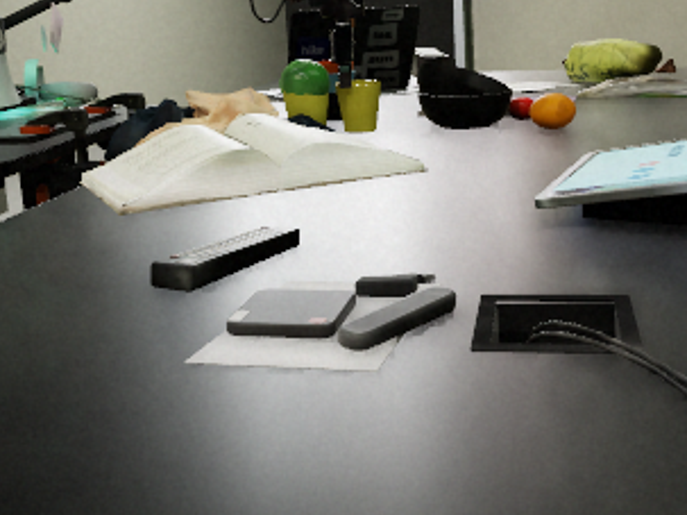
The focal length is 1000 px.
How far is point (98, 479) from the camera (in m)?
0.525
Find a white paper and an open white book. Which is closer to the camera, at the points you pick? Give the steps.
White paper: pixel (257, 348), depth ≈ 70.3 cm
Open white book: pixel (175, 155), depth ≈ 126.1 cm
Compare the depths: 70.3 < 126.1
Answer: white paper
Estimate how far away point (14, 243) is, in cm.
102.6
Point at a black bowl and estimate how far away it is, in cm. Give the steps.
Pixel: (461, 112)
Edge pixels: (422, 110), (509, 108)
Apparent size = √((509 − 422)² + (110 − 108)²) = 87 px
True size ≈ 14.9 cm
Distance = focal length × true size ÷ apparent size = 1000 × 14.9 ÷ 87 = 171.3 cm
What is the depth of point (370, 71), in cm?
224.2
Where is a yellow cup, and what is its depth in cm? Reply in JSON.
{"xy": [361, 116], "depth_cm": 169.0}
